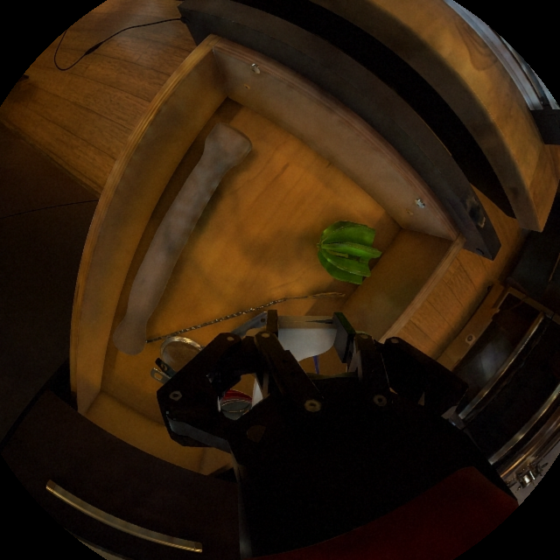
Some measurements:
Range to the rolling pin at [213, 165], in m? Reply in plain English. About 0.171 m.
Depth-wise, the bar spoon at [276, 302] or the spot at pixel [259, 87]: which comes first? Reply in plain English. The spot at pixel [259, 87] is the nearer one.
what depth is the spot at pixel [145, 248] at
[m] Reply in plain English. That's 0.225 m.
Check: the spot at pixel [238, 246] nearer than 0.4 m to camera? yes
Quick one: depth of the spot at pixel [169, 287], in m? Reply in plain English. It's 0.244 m away.
